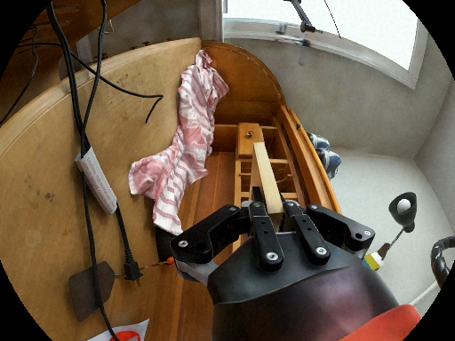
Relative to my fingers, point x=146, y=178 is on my left.
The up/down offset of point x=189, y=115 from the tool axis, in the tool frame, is 9 centimeters up.
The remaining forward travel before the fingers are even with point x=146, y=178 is 4 centimeters.
